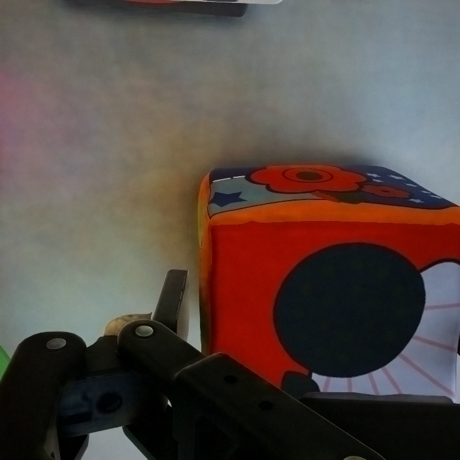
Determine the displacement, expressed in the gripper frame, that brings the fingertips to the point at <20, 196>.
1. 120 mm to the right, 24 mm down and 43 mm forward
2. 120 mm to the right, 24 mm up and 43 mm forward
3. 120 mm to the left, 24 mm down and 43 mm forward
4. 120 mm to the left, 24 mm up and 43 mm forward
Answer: 4.
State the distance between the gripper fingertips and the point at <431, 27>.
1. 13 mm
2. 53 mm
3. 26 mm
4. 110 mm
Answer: 4.
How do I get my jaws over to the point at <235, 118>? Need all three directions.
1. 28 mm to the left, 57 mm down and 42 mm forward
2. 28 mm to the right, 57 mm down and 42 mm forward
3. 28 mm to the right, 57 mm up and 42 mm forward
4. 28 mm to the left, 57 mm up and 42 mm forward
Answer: 4.
